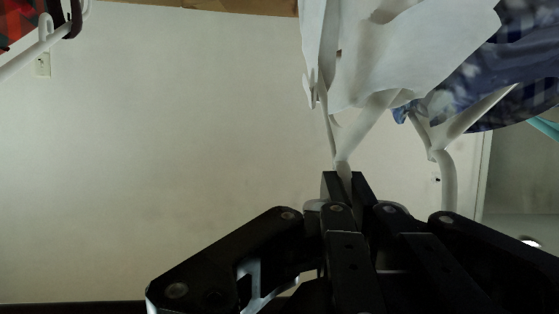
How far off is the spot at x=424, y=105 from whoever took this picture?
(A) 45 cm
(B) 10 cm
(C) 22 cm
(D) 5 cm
C
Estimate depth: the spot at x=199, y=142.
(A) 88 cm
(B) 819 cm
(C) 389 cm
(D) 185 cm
D
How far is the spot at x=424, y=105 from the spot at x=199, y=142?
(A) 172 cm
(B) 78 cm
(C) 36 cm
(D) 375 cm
A
